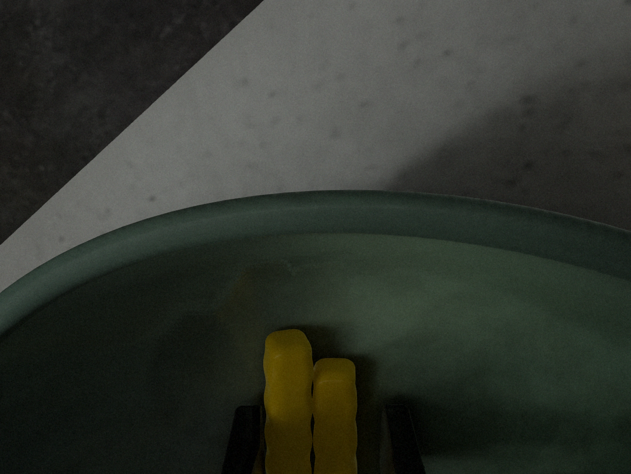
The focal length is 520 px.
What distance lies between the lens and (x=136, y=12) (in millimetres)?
1051

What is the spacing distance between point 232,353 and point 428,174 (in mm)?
69

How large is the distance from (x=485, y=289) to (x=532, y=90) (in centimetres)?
4.7

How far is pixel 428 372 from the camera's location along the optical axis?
0.464 ft

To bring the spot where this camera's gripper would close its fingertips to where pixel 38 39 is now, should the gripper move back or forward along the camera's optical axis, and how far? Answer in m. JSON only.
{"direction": "forward", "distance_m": 0.976}

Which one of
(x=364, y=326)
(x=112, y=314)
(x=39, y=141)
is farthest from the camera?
(x=39, y=141)

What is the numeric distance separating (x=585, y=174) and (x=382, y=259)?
0.053m

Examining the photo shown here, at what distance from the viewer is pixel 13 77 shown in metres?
1.164

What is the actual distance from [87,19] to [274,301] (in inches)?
45.42

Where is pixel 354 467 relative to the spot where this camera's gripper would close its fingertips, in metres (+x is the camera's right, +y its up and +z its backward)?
(0.009, -0.009, 0.002)

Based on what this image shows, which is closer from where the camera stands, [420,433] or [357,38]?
[357,38]

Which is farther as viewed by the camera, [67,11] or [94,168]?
[67,11]

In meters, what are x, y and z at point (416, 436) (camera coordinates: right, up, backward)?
(0.029, -0.056, -0.148)

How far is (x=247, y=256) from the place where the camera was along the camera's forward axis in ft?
0.325

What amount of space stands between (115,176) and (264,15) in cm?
6.5

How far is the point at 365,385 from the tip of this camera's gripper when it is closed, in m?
0.017

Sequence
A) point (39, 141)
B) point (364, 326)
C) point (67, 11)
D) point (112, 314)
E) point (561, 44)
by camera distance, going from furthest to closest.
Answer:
point (39, 141) > point (67, 11) > point (364, 326) > point (561, 44) > point (112, 314)

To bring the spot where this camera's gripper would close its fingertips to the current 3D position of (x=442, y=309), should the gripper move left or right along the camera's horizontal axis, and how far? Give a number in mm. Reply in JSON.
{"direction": "right", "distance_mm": 30}

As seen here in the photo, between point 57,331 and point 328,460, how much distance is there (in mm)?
86

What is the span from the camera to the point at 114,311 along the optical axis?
9.0 cm

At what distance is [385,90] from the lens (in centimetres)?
13.0

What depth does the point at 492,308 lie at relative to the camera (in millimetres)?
124

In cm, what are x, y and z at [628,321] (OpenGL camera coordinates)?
(5.7, -1.5, -9.5)

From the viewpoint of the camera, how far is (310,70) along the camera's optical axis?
5.23 inches

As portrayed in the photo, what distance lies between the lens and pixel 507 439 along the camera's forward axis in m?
0.141

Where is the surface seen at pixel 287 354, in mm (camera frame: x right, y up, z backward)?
(-7, -29, -129)
